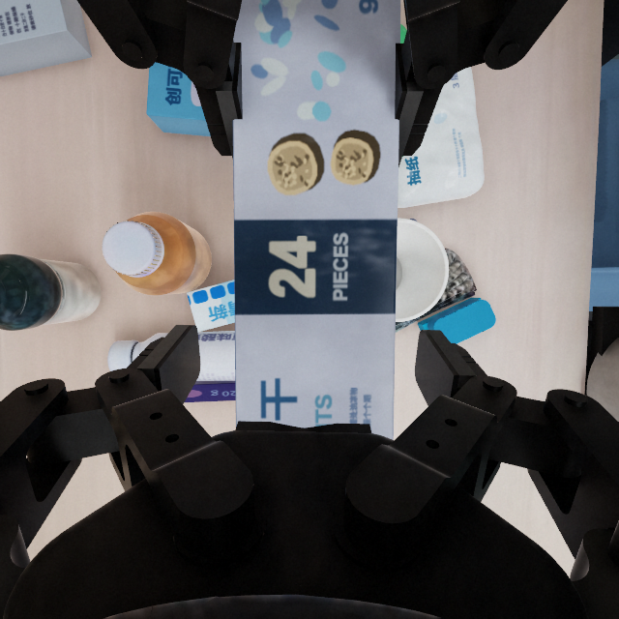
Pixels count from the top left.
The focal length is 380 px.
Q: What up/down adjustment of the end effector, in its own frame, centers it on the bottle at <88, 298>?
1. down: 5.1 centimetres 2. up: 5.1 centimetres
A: 1.
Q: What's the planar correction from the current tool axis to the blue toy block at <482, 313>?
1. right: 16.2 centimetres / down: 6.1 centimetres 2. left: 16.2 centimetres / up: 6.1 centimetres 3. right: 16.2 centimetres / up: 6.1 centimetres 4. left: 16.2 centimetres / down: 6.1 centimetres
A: 1.
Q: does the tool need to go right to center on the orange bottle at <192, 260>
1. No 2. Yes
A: 1.
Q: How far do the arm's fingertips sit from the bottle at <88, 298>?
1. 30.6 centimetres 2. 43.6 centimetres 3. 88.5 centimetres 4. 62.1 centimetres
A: 1.
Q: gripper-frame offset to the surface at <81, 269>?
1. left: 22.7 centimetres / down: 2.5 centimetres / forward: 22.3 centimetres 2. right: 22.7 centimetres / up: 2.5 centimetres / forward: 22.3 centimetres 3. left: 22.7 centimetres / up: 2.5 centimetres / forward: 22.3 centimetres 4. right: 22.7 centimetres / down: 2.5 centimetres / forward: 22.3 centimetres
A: 1.
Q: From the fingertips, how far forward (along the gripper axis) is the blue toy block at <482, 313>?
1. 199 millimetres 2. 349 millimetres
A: 1.
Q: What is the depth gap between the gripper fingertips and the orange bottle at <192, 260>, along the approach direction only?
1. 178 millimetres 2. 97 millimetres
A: 1.
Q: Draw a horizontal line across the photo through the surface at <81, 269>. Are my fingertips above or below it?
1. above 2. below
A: 2.
